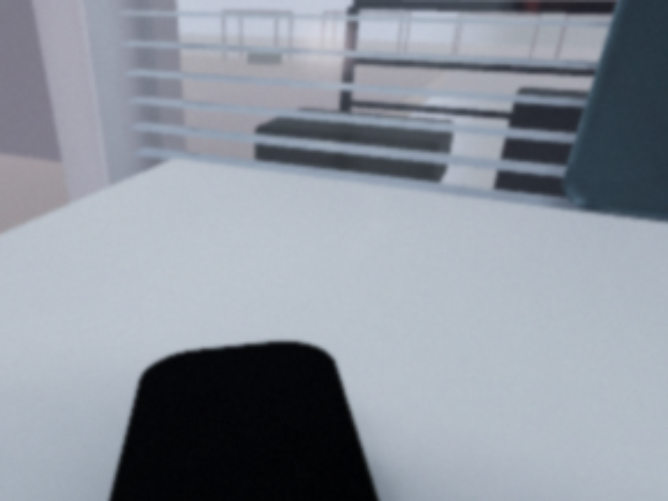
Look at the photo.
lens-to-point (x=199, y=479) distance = 8.8 cm.
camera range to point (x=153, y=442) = 9.9 cm.
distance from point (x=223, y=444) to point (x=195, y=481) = 1.0 cm.
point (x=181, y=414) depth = 10.5 cm.
